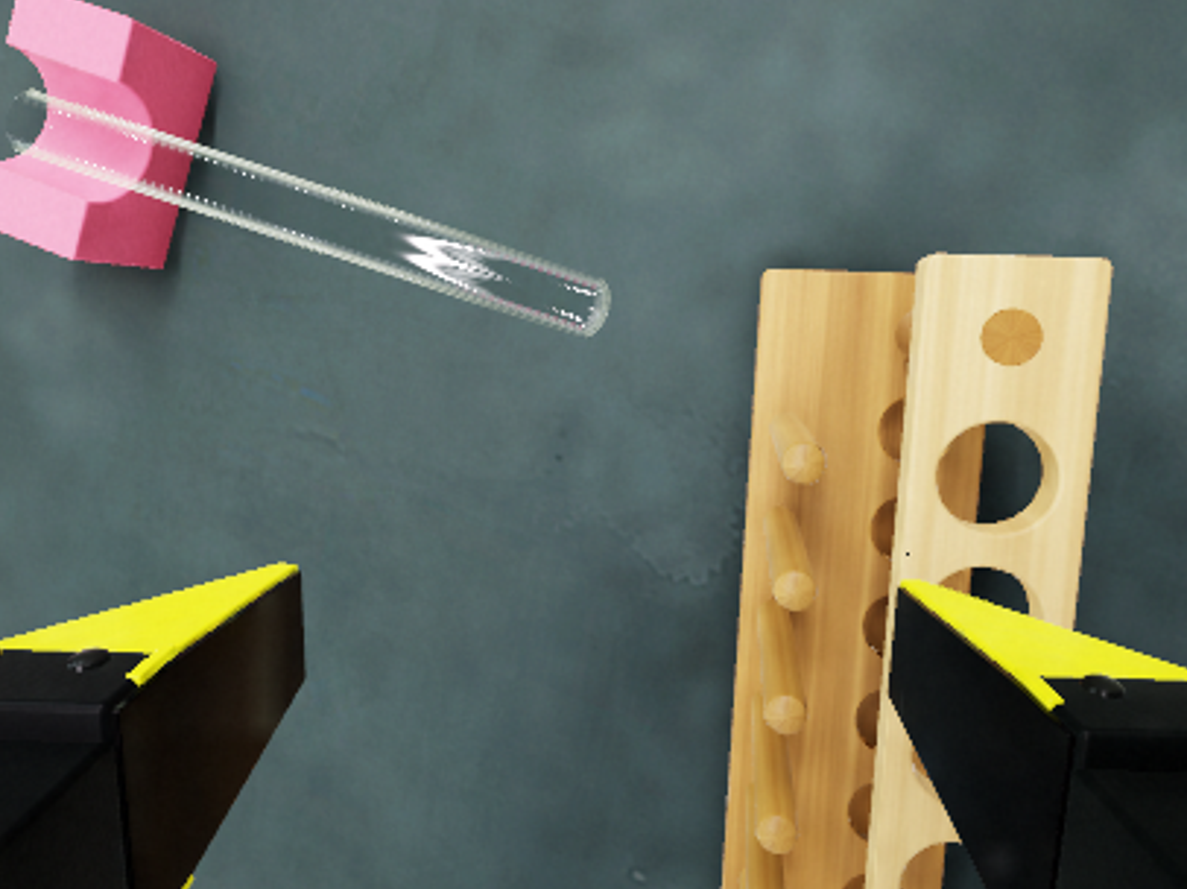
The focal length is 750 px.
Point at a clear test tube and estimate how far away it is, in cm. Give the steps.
Position in the image: (179, 162)
Endpoints: (6, 114), (607, 313)
Size in pixels = √((607 − 6)² + (313 − 114)²) = 633 px
Actual size ≈ 19.9 cm
Distance = focal length × actual size ÷ size in pixels = 750 × 19.9 ÷ 633 = 23.6 cm
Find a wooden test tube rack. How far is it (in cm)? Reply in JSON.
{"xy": [922, 349], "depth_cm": 15.1}
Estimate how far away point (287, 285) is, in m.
0.267
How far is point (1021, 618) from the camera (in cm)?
9.4
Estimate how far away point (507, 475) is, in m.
0.259
